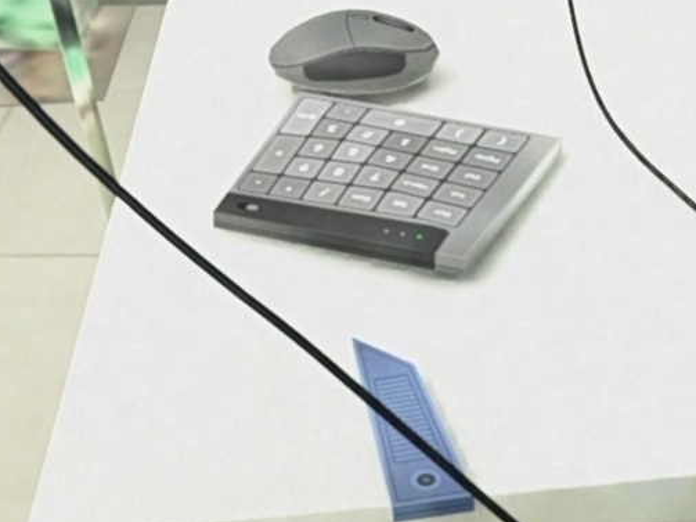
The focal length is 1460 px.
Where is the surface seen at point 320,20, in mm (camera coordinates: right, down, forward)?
(-15, -131, 806)

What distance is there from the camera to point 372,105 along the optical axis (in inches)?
30.30

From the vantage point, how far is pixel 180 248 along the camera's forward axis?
348 millimetres

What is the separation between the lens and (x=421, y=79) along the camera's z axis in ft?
2.652

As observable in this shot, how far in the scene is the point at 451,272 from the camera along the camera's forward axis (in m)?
0.653

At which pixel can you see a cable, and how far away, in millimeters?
[688, 201], 688 millimeters

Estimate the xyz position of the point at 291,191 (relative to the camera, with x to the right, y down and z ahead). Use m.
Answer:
(-0.028, -0.033, 0.709)

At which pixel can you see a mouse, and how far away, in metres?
(354, 61), 0.789 metres

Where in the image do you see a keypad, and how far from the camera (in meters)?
(458,190), 0.696 meters

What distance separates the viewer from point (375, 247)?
66.7 cm

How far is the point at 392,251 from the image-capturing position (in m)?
0.664

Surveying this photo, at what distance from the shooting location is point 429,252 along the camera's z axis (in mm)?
654

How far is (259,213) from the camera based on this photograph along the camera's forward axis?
698mm
